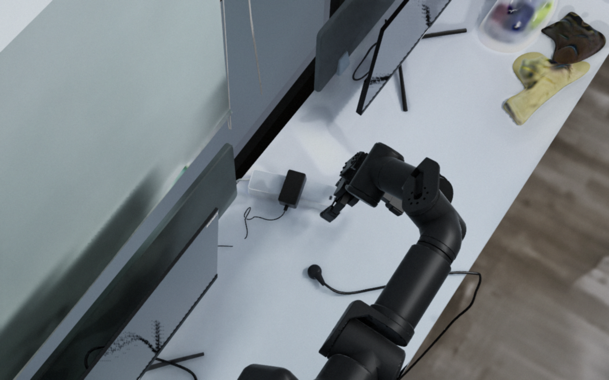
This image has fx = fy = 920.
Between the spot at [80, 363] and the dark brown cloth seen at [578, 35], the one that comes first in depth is the spot at [80, 363].
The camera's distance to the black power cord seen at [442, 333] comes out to two hundred fifty-four centimetres.
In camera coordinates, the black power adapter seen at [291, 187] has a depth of two hundred twenty-seven centimetres.
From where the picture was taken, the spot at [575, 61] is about two hundred fifty-six centimetres away.
